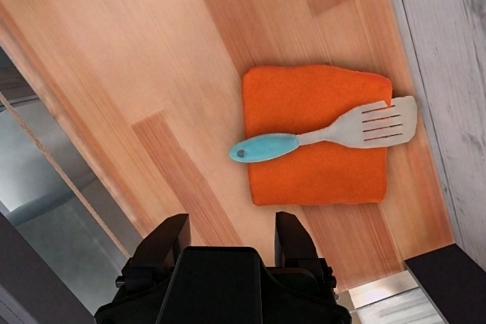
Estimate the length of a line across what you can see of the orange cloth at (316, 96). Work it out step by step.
Real size ≈ 10.5 cm
Edges: (242, 104), (392, 89)
Size in pixels = √((392 - 242)² + (104 - 89)²) = 151 px
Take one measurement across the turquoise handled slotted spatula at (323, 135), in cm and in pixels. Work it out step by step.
Real size ≈ 13.9 cm
Edges: (230, 155), (416, 116)
Size in pixels = √((416 - 230)² + (155 - 116)²) = 190 px
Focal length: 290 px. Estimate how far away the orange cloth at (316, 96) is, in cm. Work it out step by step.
Depth = focal length × real size / size in pixels = 290 × 10.5 / 151 = 20.2 cm
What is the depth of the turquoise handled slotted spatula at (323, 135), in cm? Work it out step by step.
Depth = focal length × real size / size in pixels = 290 × 13.9 / 190 = 21.2 cm
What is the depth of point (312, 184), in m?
0.23
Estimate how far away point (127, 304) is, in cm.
10.9
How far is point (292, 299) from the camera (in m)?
0.11
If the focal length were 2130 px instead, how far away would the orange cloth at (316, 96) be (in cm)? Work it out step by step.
Depth = focal length × real size / size in pixels = 2130 × 10.5 / 151 = 148.1 cm
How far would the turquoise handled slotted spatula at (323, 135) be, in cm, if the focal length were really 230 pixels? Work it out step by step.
Depth = focal length × real size / size in pixels = 230 × 13.9 / 190 = 16.8 cm
